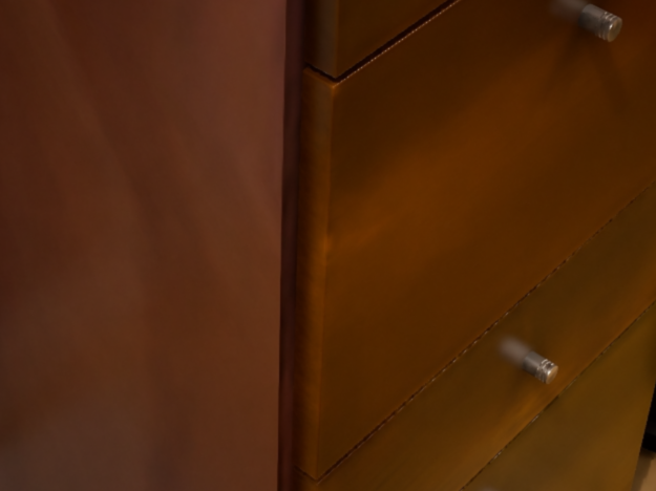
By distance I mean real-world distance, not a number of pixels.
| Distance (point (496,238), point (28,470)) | 12.9 inches. |
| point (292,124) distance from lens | 24.8 inches. |
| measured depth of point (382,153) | 26.1 inches. |
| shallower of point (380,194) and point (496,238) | Point (380,194). |
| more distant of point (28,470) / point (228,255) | Point (28,470). |
